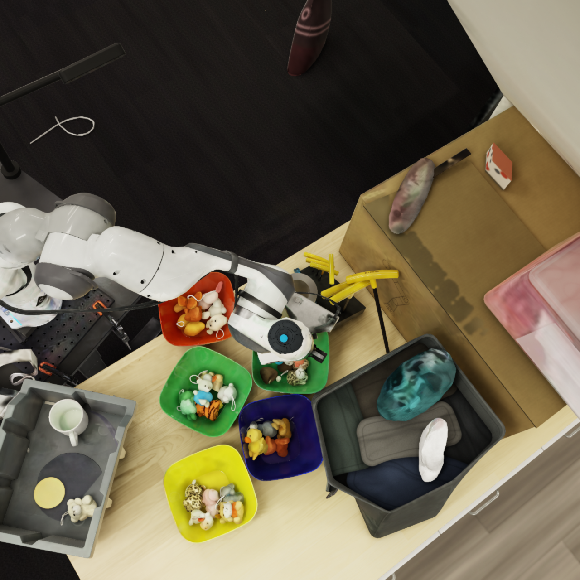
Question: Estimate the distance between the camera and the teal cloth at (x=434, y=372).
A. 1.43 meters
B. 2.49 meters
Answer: A

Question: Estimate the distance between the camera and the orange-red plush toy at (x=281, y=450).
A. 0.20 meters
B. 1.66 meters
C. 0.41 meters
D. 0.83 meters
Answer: B

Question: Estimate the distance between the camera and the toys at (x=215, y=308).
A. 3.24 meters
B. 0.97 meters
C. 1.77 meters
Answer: C

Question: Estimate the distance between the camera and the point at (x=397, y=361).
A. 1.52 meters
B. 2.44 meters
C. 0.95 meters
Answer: A

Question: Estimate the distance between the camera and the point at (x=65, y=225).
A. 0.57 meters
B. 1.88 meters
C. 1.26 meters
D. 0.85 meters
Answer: C

